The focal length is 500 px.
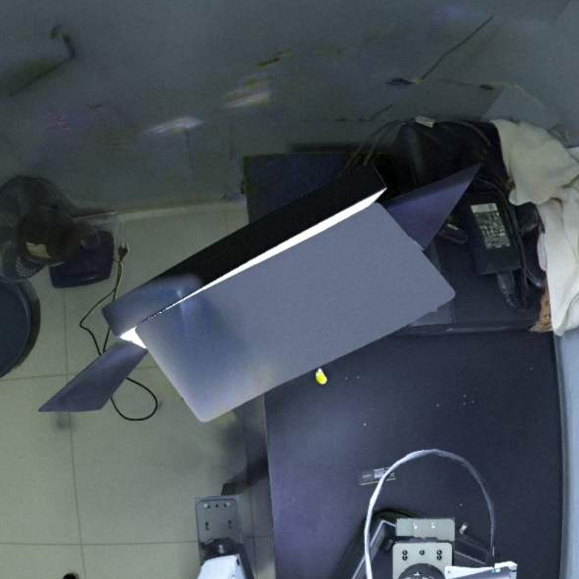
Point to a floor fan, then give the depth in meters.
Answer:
(14, 244), 1.240 meters

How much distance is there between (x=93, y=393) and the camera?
40.4 centimetres

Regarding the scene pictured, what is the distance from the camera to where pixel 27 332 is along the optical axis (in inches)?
59.76

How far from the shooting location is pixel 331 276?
317mm

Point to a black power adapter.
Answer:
(487, 234)

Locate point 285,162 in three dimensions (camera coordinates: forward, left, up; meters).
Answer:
(0.982, 0.005, 0.252)

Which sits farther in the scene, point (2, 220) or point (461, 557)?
point (2, 220)

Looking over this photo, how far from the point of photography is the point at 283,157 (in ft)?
3.228

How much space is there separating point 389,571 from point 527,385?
0.450 meters

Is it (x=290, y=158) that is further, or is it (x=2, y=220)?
(x=2, y=220)

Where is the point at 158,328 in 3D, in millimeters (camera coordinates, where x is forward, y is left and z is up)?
(306, 82, -23)

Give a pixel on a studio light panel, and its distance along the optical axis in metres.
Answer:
[333, 276], 0.317 metres

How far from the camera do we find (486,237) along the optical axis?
0.775 m

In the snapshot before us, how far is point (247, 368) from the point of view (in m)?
0.281

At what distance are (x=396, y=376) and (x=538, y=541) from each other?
0.467 metres

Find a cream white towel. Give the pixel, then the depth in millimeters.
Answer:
(575, 288), 760 millimeters

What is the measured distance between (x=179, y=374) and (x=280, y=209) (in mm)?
130

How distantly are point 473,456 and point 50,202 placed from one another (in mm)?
1283

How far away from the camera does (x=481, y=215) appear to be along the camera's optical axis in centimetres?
77.9

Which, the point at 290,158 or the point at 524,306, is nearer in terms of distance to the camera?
the point at 524,306

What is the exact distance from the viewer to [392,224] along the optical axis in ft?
1.102
